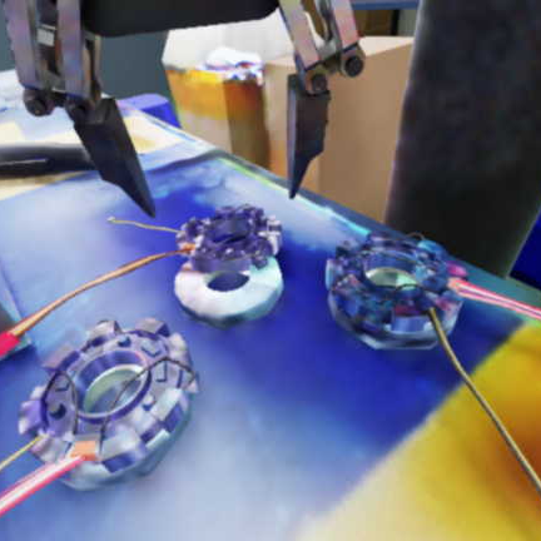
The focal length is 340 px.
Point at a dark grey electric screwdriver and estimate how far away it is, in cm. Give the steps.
Pixel: (0, 155)
Opposite edges: (10, 142), (12, 180)
Apparent size = √((12 - 10)² + (180 - 142)²) = 38 px
Physical size ≈ 3.6 cm
Depth = focal length · physical size / apparent size = 340 · 3.6 / 38 = 32.2 cm
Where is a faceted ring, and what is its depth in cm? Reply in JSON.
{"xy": [385, 331], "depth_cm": 14.9}
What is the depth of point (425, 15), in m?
0.238
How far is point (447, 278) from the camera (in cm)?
15.5
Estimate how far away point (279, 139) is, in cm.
105.3
